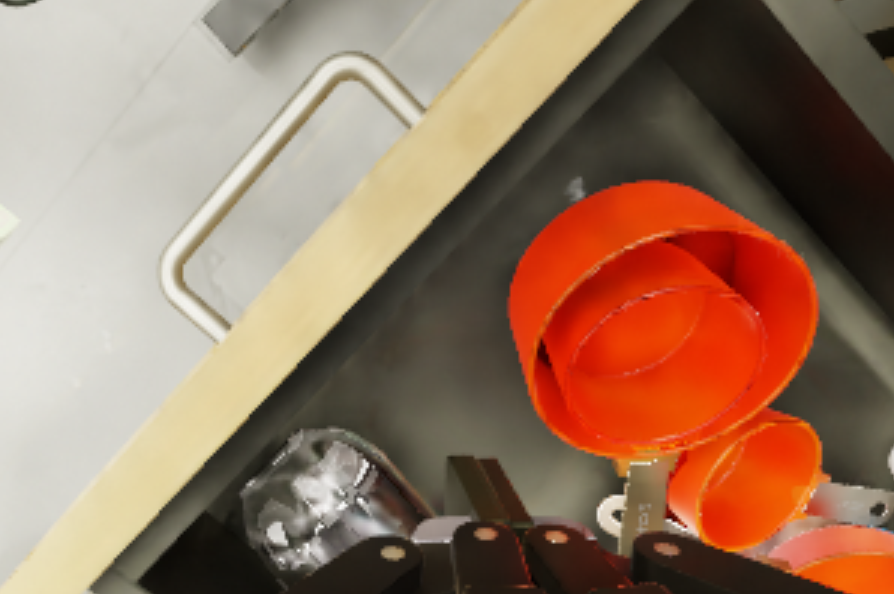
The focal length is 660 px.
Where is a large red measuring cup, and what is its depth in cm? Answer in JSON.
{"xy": [661, 217], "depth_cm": 19.5}
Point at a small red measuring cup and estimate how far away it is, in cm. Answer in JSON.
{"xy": [733, 484], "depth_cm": 27.6}
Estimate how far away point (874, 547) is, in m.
0.242
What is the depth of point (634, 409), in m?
0.249
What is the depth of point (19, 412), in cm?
103.3
